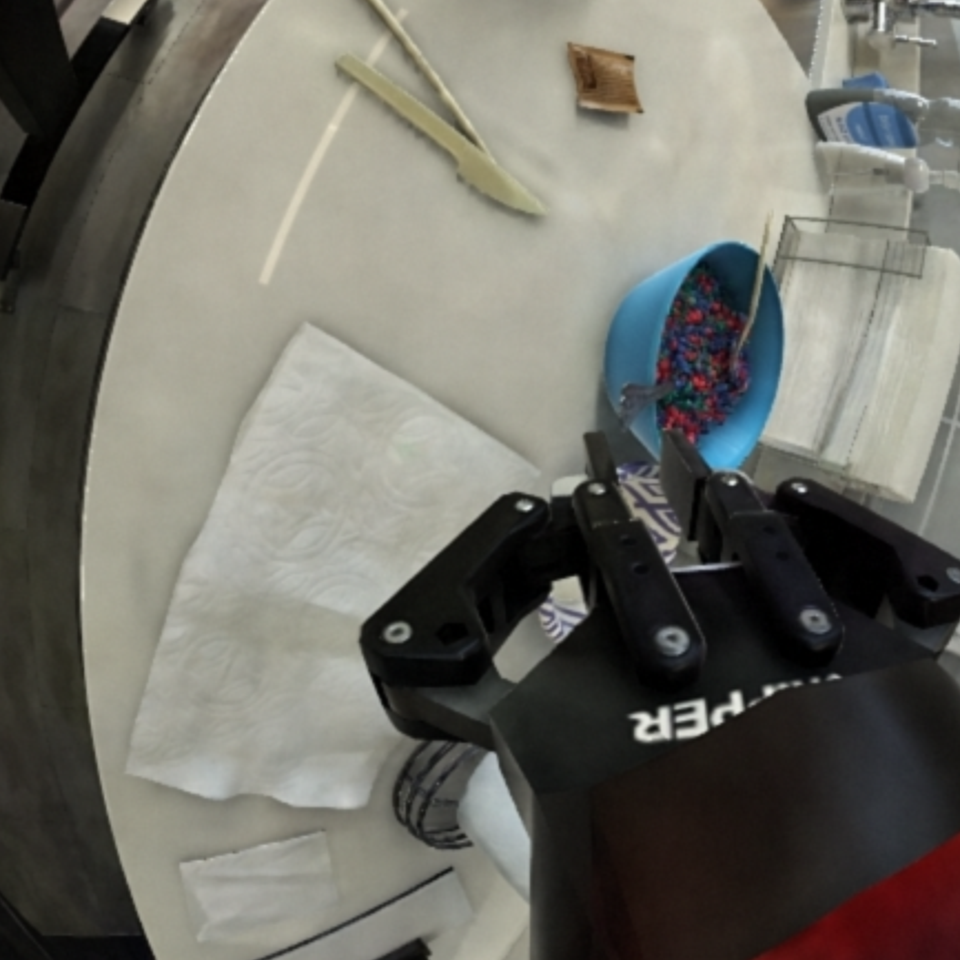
Along the tool axis, the blue bowl at (630,338) sits beyond the tool tip by 0.150 meters.
The horizontal offset in the image from the tool tip to the utensil at (484,178) is 0.055 meters left.
Measured against the claw, pixel (344,655) lies left.
Relative to where the gripper currently aims, the whitish rectangular slab at (950,335) lies 0.339 meters right and 0.034 meters up.
The forward distance from the fingertips along the gripper's axis to the utensil at (484,178) is 0.133 meters.
